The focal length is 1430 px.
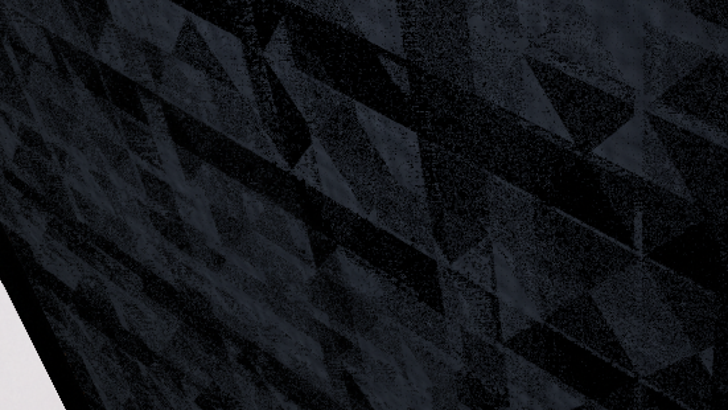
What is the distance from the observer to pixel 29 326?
0.739m

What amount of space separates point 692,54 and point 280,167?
0.551 ft

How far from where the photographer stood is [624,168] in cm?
28.9

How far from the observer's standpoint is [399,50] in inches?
12.51

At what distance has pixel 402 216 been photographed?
369mm

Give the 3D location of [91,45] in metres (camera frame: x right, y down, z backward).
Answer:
(-0.084, -0.049, -0.439)

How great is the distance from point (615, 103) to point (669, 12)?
32 millimetres

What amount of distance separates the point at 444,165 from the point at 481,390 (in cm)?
8.9

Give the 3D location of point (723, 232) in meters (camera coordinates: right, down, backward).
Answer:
(0.069, 0.005, -0.279)

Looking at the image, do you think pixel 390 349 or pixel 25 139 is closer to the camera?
pixel 390 349

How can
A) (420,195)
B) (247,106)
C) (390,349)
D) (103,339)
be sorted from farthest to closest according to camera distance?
(103,339) > (390,349) > (247,106) > (420,195)

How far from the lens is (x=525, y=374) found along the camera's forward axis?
37.8 centimetres

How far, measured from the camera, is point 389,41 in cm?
31.8

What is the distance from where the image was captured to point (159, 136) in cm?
44.8

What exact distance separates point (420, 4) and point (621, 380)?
0.107m

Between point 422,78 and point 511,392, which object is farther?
point 511,392

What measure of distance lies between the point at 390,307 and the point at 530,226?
0.092m

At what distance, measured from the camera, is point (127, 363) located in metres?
0.649

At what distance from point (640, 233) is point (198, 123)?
165 millimetres

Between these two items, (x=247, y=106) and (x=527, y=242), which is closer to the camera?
(x=527, y=242)

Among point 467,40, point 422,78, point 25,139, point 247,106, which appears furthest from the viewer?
point 25,139

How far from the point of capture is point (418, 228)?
367 millimetres

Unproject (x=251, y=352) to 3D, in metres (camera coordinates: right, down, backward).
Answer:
(-0.041, 0.054, -0.520)
